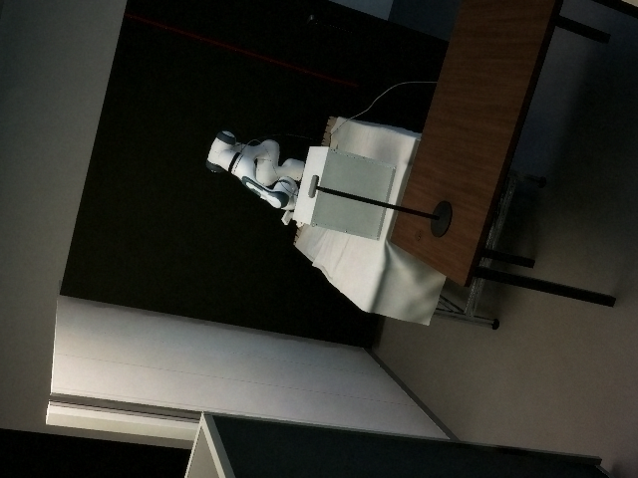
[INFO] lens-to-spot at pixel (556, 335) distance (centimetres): 335
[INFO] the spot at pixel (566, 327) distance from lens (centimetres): 331
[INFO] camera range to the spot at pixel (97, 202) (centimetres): 422
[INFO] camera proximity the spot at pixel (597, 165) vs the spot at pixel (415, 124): spot at pixel (597, 165)
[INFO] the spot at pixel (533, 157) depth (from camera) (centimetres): 379
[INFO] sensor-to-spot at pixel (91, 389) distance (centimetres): 326
